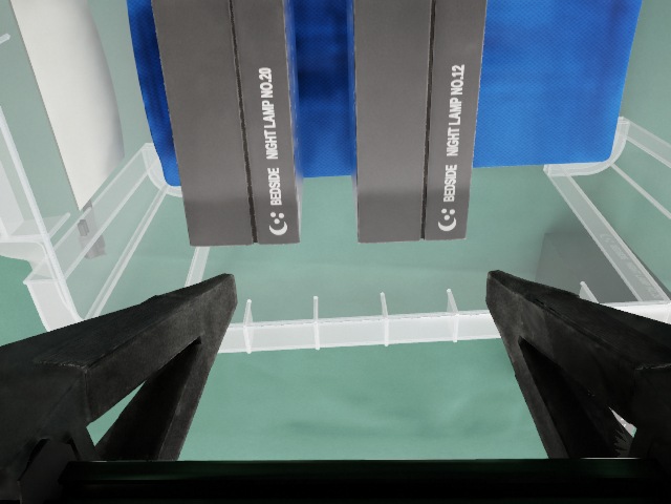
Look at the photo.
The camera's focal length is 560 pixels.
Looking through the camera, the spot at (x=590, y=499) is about 8 centimetres away.
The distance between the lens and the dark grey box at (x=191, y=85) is 23 centimetres.
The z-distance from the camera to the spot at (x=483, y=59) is 32 centimetres.
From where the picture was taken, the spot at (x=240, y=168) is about 25 centimetres away.
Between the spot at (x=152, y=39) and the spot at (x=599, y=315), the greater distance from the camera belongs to the spot at (x=152, y=39).
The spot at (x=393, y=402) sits 49 centimetres from the camera.
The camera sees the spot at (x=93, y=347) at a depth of 10 centimetres.
